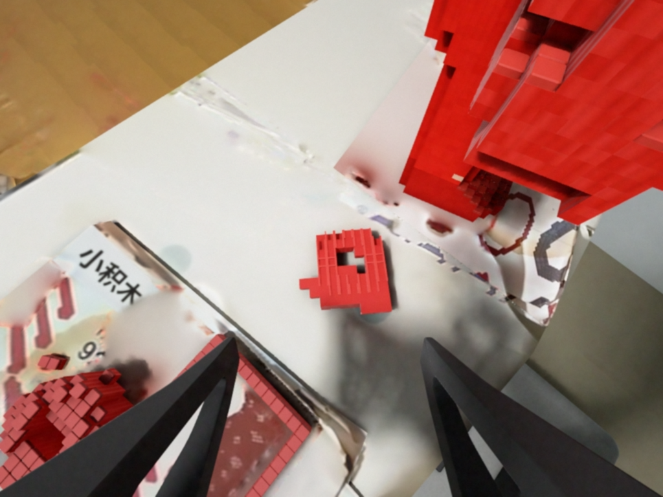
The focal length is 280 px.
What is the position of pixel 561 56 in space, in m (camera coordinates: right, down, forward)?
(0.053, -0.045, 0.065)

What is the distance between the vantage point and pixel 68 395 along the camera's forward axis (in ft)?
0.529

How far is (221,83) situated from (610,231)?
3.981 ft

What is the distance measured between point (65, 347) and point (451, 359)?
0.255m

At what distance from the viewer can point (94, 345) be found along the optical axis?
7.90 inches

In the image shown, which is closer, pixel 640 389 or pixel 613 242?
pixel 640 389

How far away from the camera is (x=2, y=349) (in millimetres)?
200

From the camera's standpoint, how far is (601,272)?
0.960 m

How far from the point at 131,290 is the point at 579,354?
1.167m

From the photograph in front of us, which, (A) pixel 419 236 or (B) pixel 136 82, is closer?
(A) pixel 419 236

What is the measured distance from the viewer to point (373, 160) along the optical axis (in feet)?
0.847

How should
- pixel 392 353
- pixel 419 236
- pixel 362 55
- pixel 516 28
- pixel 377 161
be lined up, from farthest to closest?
1. pixel 362 55
2. pixel 377 161
3. pixel 419 236
4. pixel 392 353
5. pixel 516 28

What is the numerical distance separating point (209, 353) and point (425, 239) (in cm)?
18.6

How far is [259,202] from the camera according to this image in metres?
0.246

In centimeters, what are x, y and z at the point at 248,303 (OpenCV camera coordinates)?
(-6.4, 4.2, 21.7)

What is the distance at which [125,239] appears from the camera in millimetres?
230

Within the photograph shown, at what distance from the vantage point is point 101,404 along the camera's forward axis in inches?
6.63
